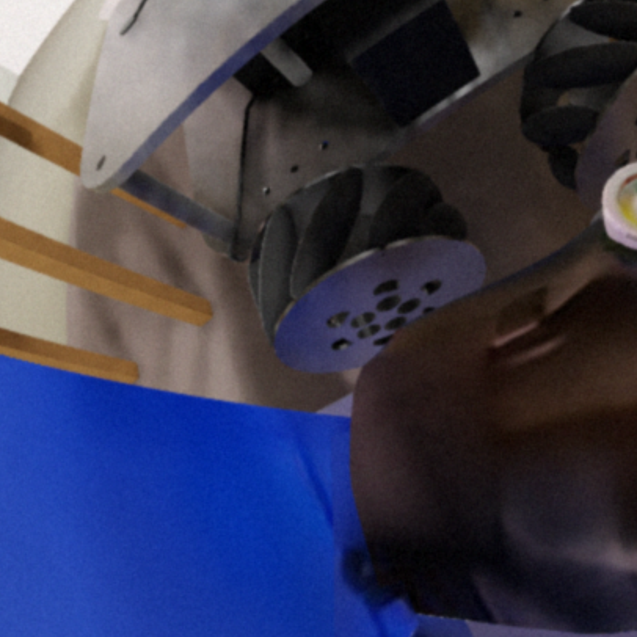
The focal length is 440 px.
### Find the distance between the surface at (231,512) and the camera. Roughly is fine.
It's roughly 21 cm from the lens.

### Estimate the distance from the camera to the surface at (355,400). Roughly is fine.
Looks like 26 cm.

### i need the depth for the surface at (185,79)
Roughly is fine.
Around 24 cm.

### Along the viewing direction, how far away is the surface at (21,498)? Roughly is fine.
It's roughly 13 cm from the lens.

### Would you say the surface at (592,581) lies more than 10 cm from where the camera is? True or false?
True

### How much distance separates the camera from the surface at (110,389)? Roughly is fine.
I'd say 20 cm.

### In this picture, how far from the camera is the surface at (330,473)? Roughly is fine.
Maybe 30 cm.

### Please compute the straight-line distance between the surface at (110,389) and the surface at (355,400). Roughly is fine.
Around 14 cm.

